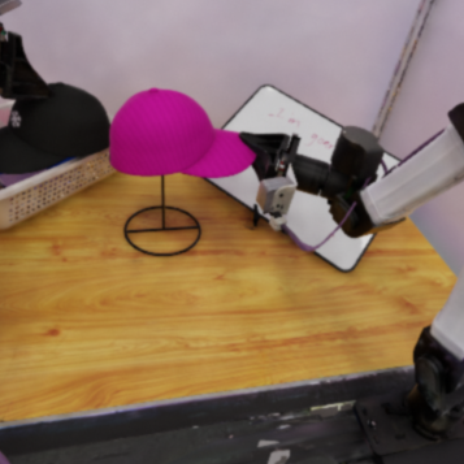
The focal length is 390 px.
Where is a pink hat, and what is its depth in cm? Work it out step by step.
Pixel: (189, 135)
Edges: (181, 174), (183, 93)
Apparent size = √((183 − 181)² + (174 − 93)²) = 81 px
Physical size ≈ 13.3 cm
Distance from the camera = focal length × physical size / apparent size = 390 × 13.3 / 81 = 64.0 cm
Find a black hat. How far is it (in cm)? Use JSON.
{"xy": [42, 147], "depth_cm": 67.2}
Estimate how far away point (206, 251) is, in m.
0.741
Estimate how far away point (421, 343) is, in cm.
48.7
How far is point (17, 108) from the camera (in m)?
0.672
